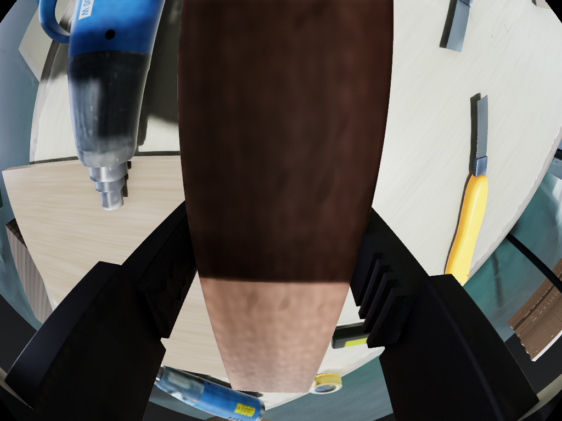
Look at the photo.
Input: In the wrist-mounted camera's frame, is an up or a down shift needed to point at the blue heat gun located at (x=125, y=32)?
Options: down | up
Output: up
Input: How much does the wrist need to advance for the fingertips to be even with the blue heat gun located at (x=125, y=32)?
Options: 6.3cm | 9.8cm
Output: 6.3cm
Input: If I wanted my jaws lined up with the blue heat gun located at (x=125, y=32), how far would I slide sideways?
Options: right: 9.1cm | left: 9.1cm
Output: left: 9.1cm
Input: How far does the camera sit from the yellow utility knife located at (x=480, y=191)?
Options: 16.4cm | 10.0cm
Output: 16.4cm
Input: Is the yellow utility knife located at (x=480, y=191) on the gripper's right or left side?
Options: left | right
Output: right
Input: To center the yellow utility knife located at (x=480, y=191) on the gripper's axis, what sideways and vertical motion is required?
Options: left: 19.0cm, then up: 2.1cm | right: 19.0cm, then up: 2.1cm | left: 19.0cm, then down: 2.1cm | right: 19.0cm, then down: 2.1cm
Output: right: 19.0cm, then down: 2.1cm
